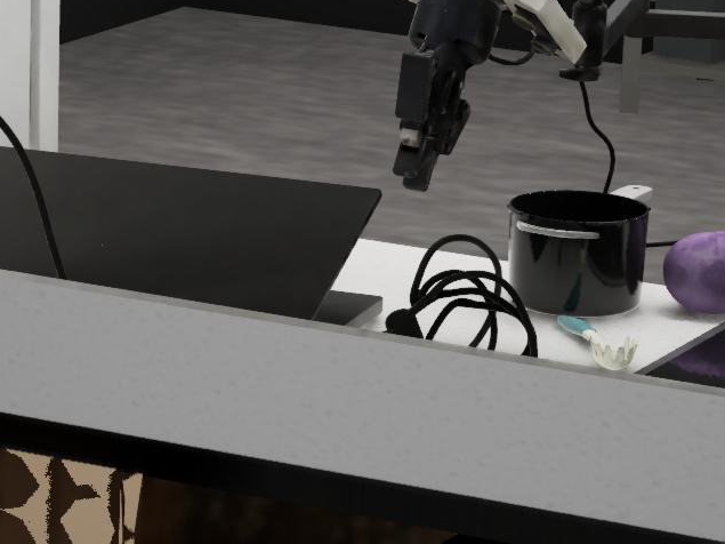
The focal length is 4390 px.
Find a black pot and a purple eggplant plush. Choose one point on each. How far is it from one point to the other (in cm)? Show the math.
Black pot: at (553, 230), depth ≈ 350.0 cm
Purple eggplant plush: at (722, 279), depth ≈ 353.3 cm
Difference across the image ≈ 14.3 cm
Depth difference = 353.3 - 350.0 = 3.3 cm
Total distance = sqrt(difference across the image^2 + depth difference^2) = sqrt(14.3^2 + 3.3^2) = 14.7 cm
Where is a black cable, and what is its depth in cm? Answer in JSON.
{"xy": [442, 242], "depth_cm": 333.9}
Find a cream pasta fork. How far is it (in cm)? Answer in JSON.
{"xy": [601, 346], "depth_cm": 341.2}
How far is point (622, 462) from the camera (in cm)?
298.8
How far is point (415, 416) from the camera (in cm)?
305.3
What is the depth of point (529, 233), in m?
3.53
